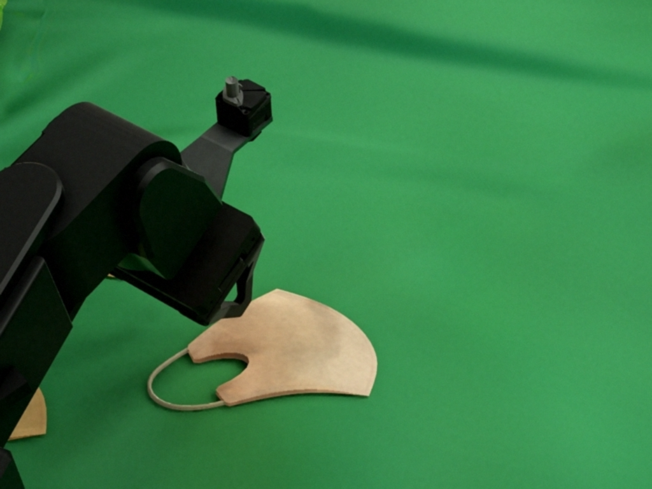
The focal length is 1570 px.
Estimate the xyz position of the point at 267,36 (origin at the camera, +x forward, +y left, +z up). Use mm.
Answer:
(1367, 51, 181)

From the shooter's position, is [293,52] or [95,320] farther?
[293,52]

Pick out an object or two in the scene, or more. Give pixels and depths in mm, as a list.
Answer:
- pale beige mask (313, 360): 1030 mm

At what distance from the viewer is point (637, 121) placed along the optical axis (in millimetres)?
1308

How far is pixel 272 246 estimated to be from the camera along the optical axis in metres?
1.13

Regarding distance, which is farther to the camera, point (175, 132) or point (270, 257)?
point (175, 132)

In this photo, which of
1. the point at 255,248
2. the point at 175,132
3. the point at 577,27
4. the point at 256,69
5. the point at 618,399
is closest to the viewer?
the point at 255,248

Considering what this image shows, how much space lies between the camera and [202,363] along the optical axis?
103.0 centimetres

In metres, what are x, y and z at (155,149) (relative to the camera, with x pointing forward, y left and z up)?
(0.845, 0.092, 0.051)

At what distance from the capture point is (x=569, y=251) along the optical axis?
1159 mm

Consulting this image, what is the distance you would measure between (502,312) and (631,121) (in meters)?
0.29

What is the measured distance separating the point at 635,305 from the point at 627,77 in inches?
12.36

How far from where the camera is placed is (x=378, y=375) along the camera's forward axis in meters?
1.03

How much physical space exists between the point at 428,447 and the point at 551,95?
445 mm

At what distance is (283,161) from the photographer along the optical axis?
48.02 inches

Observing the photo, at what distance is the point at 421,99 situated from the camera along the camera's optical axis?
1.31 m

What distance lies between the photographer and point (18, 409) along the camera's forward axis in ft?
2.64

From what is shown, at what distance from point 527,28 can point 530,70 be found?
0.243ft
